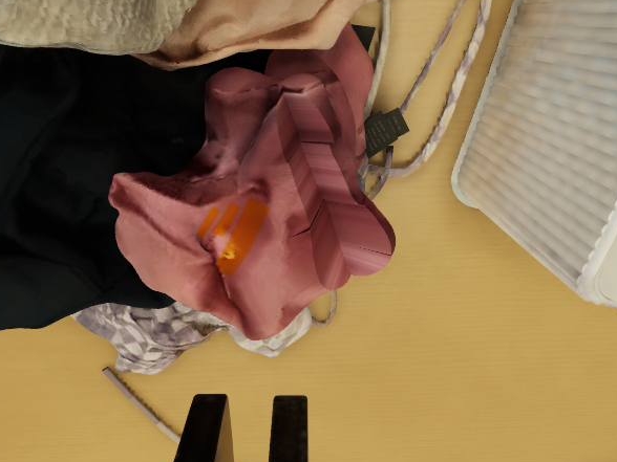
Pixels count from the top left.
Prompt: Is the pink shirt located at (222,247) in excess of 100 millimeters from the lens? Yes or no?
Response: yes

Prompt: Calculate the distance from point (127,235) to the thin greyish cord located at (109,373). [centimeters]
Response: Straight line: 21.8 centimeters.

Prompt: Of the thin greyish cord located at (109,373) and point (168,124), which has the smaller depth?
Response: point (168,124)

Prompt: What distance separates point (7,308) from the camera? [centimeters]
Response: Maybe 28.6 centimeters.

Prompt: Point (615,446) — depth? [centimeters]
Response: Point (615,446) sits about 47.7 centimeters away.

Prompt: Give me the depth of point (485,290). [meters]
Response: Roughly 0.397 meters.

